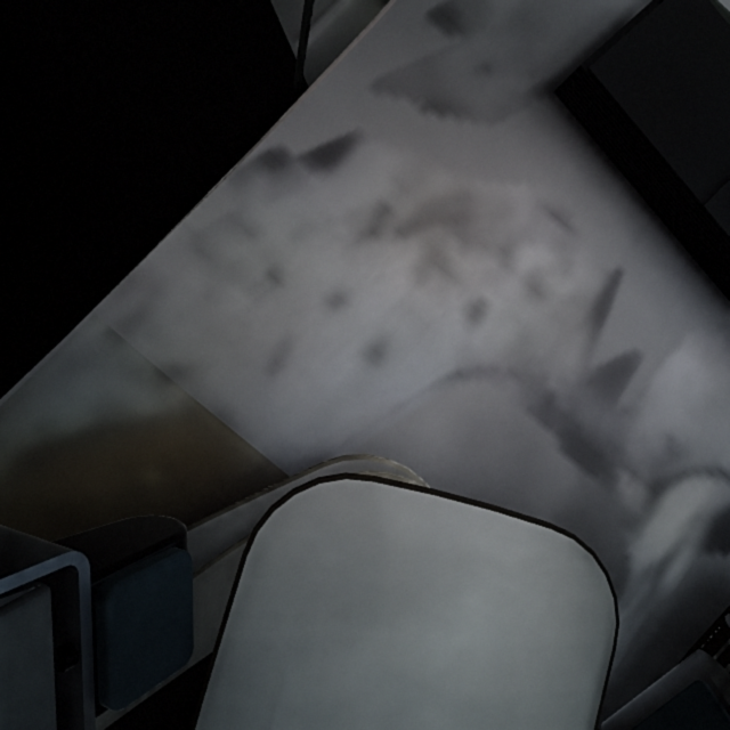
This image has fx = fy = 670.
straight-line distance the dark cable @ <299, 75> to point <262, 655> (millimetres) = 320
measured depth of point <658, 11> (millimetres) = 172
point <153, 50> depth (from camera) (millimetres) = 496
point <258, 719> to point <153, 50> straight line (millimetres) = 498
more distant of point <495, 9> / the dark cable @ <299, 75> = dark cable @ <299, 75>
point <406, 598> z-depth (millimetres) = 121
